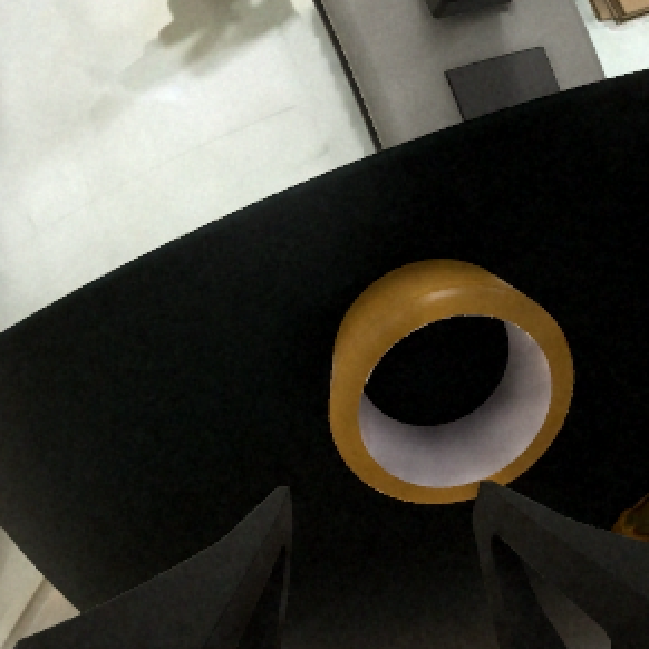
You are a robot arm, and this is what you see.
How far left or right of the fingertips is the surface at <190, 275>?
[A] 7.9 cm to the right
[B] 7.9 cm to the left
B
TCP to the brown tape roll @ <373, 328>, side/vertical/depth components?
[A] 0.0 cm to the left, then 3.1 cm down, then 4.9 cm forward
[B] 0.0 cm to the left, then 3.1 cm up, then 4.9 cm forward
B
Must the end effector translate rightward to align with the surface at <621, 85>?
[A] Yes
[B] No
A
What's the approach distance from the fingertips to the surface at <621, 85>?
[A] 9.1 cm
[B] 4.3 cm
A
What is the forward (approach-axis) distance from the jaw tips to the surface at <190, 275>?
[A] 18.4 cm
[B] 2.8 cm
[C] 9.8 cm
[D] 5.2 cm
C
